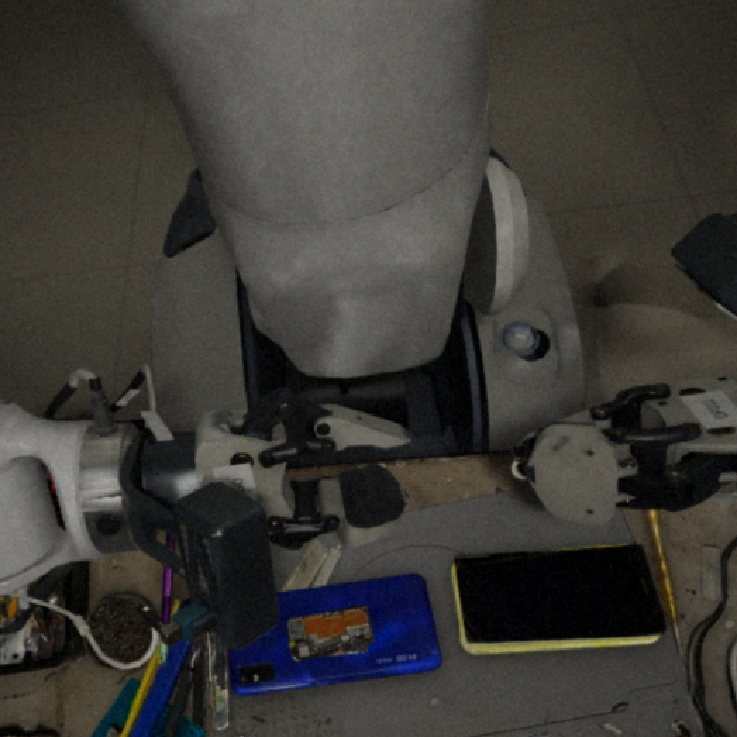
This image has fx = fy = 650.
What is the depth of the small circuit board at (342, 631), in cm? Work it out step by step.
Physical size ≈ 6.6 cm
Edge pixels: (289, 641), (371, 627)
Size in the image = √((371 − 289)² + (641 − 627)²) = 83 px
Distance from the camera = focal length × physical size / size in the image = 650 × 6.6 / 83 = 51.7 cm
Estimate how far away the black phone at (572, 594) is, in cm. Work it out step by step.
Physical size ≈ 14.2 cm
Edge pixels: (459, 601), (656, 589)
Size in the image = √((656 − 459)² + (601 − 589)²) = 197 px
Distance from the camera = focal length × physical size / size in the image = 650 × 14.2 / 197 = 46.9 cm
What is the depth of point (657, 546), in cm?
51.2
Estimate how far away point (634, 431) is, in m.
0.34
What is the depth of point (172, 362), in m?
0.92
